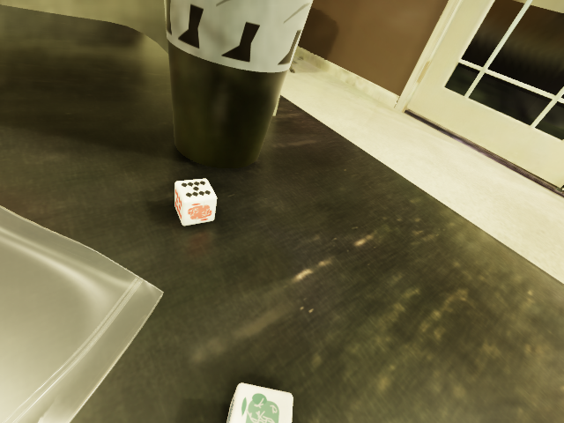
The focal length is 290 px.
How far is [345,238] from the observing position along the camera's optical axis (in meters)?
0.164

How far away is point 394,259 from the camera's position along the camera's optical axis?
0.161m

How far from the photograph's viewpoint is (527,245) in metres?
0.975

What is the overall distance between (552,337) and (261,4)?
0.690 ft

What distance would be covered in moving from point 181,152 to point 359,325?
143mm

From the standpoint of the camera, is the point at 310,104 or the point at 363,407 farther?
the point at 310,104

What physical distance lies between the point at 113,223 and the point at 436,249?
0.177 metres

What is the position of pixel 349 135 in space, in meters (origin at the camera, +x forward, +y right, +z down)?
(1.328, 0.306, -0.346)

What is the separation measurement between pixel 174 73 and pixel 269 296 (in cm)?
12.5

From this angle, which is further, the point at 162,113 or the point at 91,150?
the point at 162,113

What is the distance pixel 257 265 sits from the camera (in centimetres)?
13.4

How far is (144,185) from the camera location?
0.156 metres

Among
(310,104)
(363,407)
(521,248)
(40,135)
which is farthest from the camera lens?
(310,104)

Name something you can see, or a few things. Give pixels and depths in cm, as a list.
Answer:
- white die (188,200): 13.0 cm

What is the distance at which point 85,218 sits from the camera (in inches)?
5.11

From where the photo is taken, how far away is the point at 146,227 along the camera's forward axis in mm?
135

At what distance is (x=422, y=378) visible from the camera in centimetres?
11.3

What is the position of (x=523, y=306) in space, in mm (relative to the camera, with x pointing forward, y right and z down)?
(159, 131, 51)
